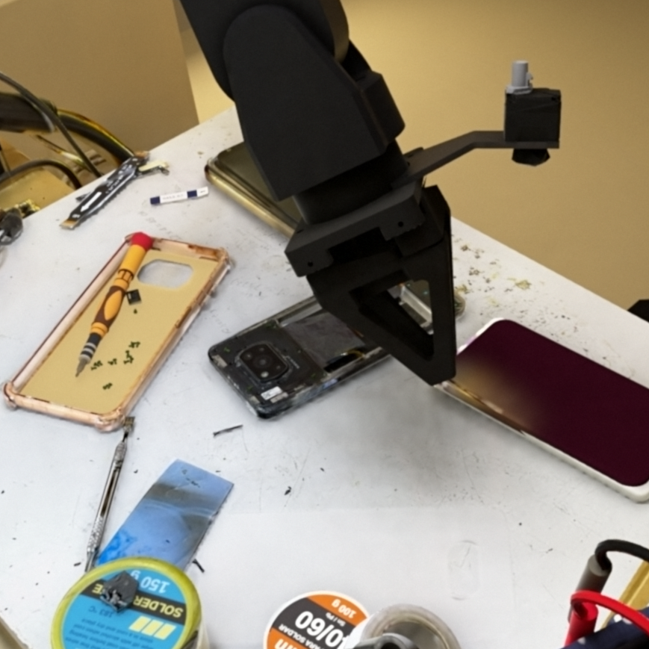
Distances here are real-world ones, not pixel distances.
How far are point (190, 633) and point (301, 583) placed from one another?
8.2 cm

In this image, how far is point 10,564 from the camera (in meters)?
0.610

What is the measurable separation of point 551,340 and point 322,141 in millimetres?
269

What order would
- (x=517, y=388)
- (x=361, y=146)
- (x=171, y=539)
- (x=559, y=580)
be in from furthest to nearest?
(x=517, y=388) > (x=171, y=539) > (x=559, y=580) > (x=361, y=146)

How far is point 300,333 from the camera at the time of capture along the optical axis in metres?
0.714

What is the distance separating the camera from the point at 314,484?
63.1 cm

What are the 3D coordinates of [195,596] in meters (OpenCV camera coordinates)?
(-0.064, 0.135, 0.534)

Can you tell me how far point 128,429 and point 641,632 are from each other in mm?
382

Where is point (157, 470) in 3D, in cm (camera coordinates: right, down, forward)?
(-10.1, 8.8, 65.0)

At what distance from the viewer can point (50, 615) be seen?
58.3 centimetres

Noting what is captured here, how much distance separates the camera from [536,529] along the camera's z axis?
23.27 inches

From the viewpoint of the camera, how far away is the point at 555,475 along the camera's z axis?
617mm

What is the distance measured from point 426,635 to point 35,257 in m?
0.445

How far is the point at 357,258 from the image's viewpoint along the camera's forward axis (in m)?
0.507

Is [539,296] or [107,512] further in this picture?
[539,296]

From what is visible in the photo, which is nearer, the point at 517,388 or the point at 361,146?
the point at 361,146

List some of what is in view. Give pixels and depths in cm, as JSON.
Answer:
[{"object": "maroon phone", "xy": [530, 387], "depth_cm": 65.3}, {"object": "blue film sheet", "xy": [144, 531], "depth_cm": 61.6}]

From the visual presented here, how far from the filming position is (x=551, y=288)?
28.95 inches
